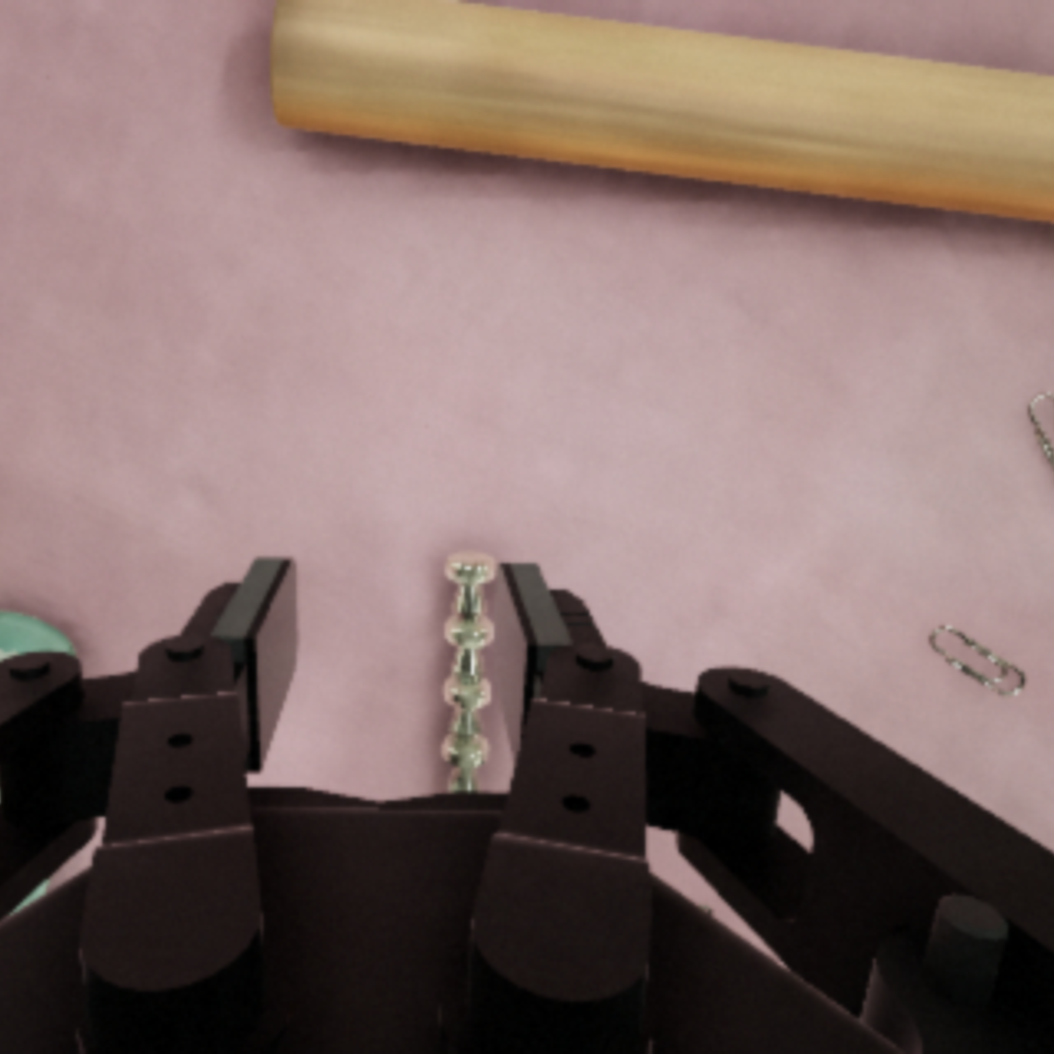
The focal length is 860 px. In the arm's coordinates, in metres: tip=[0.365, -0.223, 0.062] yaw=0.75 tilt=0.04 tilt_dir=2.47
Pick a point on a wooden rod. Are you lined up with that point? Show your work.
Wooden rod: at (788, 113)
Going straight down, the gripper lands at: (402, 534)
Gap right in the image ≈ 0.070 m
Gap up in the image ≈ 0.090 m
Image right, in the arm's axes = (cos(yaw), sin(yaw)) = (cos(0.75), sin(0.75)) = (0.732, 0.682)
Image up, in the arm's axes = (-sin(yaw), cos(yaw)) = (-0.682, 0.732)
Move = gap right × image right + gap up × image up = 0.070 × (0.732, 0.682) + 0.090 × (-0.682, 0.732) = (-0.010, 0.114) m
New position = tip + move = (0.365, -0.223) + (-0.010, 0.114) = (0.355, -0.109) m
Length of the move = √((-0.010)² + 0.114²) = 0.114 m
Lined up (within 0.02 m)? 0.114 ≥ 0.02, so no
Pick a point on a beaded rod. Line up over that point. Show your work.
Beaded rod: at (466, 736)
Going straight down, the gripper lands at: (402, 534)
Gap right in the image ≈ 0.017 m
Gap up in the image ≈ -0.048 m
Image right, in the arm's axes = (cos(yaw), sin(yaw)) = (cos(0.75), sin(0.75)) = (0.732, 0.682)
Image up, in the arm's axes = (-sin(yaw), cos(yaw)) = (-0.682, 0.732)
Move = gap right × image right + gap up × image up = 0.017 × (0.732, 0.682) + (-0.048) × (-0.682, 0.732) = (0.045, -0.024) m
New position = tip + move = (0.365, -0.223) + (0.045, -0.024) = (0.410, -0.247) m
Length of the move = √(0.045² + (-0.024)²) = 0.051 m
Lined up to begin with (within 0.02 m)? 0.051 ≥ 0.02, so no
